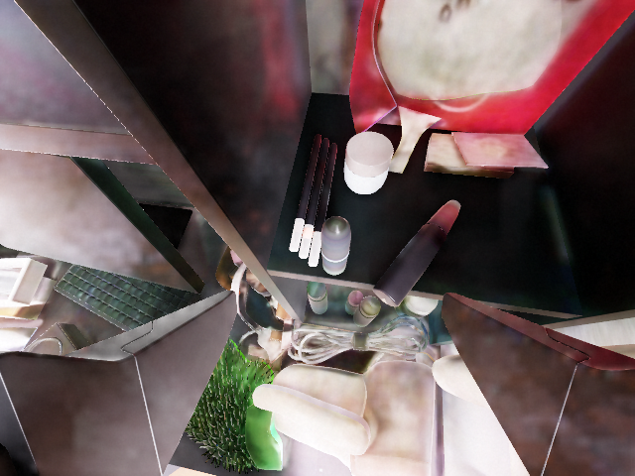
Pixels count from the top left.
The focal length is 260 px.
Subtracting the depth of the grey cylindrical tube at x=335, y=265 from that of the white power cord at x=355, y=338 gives 25.9 centimetres.
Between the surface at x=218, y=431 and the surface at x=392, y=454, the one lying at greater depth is the surface at x=218, y=431.
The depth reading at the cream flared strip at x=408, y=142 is 25.0 centimetres.
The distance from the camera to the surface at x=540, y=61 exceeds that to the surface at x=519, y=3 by 2.9 centimetres.
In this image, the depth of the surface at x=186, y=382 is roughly 7.5 centimetres.
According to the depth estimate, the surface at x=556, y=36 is 19.4 centimetres from the camera.
